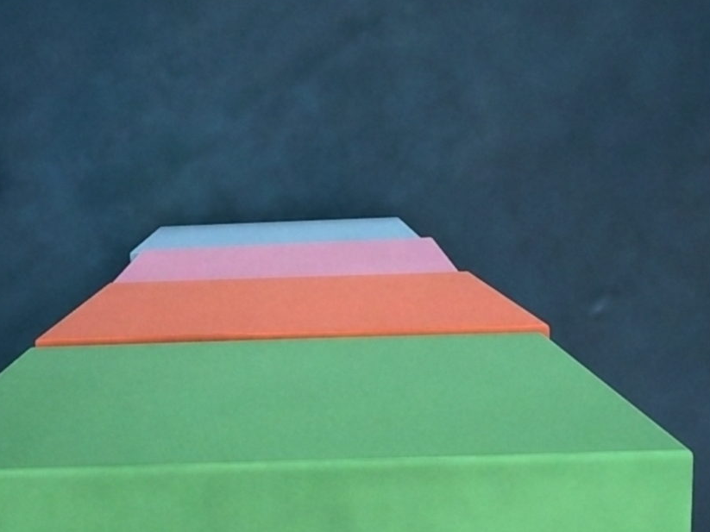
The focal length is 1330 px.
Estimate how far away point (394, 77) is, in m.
0.375
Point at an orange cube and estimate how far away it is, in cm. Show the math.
Position in the image: (187, 316)
Edges: (71, 312), (517, 304)
Size in the image = √((517 - 71)² + (312 - 304)²) = 446 px
Physical size ≈ 7.0 cm
Depth = focal length · physical size / size in the image = 1330 · 7.0 / 446 = 20.9 cm
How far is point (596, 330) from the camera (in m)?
0.392
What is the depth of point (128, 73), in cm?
37.3
